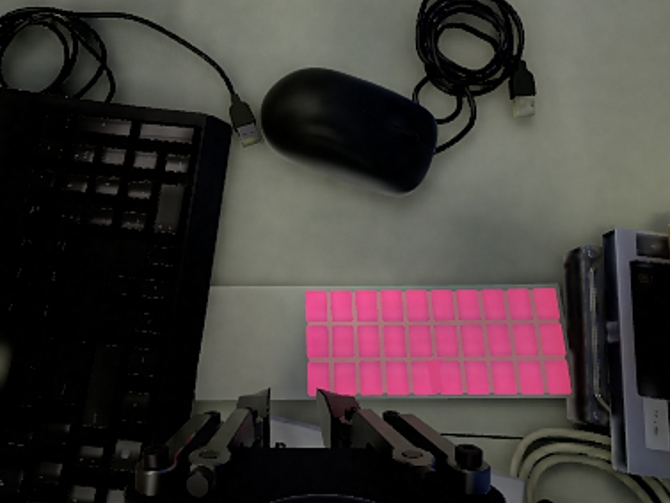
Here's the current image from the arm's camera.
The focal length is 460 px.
1. What depth would a depth sensor at the camera report for the drive caddy at (x=653, y=395)? Use a full sentence.
The distance from the camera to the drive caddy at (x=653, y=395) is 265 mm.
2. Depth of the spot at pixel (x=11, y=381) from the viewer? Use a full sentence.
In camera coordinates, the spot at pixel (x=11, y=381) has a depth of 218 mm.
3. How far away from the viewer does the black coiled usb cable at (x=519, y=79) sit? Use a full sentence.
From the lens, the black coiled usb cable at (x=519, y=79) is about 322 mm away.
4. Find the depth of the spot at pixel (x=601, y=324). Use a full sentence.
From the lens, the spot at pixel (x=601, y=324) is about 275 mm away.
